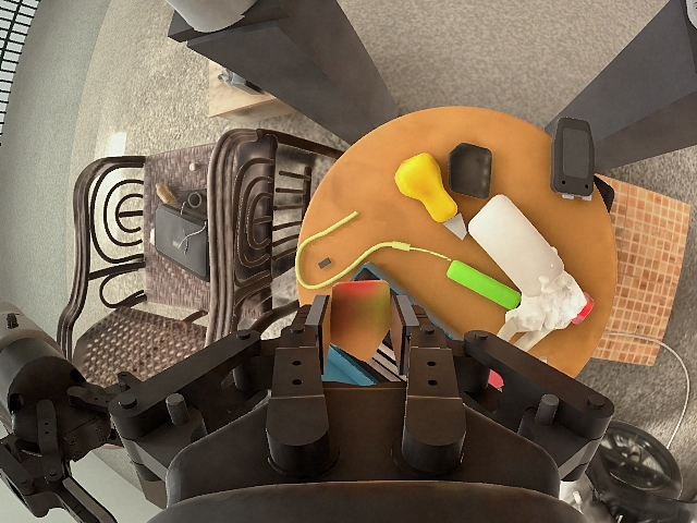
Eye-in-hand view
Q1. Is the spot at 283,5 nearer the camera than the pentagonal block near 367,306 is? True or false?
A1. false

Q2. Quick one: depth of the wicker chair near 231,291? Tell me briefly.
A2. The wicker chair near 231,291 appears at a camera distance of 580 mm.

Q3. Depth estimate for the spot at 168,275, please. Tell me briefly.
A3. Along the camera's viewing axis, the spot at 168,275 is 934 mm out.

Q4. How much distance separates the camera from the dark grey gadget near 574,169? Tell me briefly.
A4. The estimated depth of the dark grey gadget near 574,169 from the camera is 224 mm.

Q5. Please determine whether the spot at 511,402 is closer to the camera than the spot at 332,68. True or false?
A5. true

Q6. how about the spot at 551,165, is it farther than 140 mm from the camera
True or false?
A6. true

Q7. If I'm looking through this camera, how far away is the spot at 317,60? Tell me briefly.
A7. The spot at 317,60 has a depth from the camera of 411 mm.

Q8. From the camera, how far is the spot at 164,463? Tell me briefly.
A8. Relative to the camera, the spot at 164,463 sits at a depth of 59 mm.

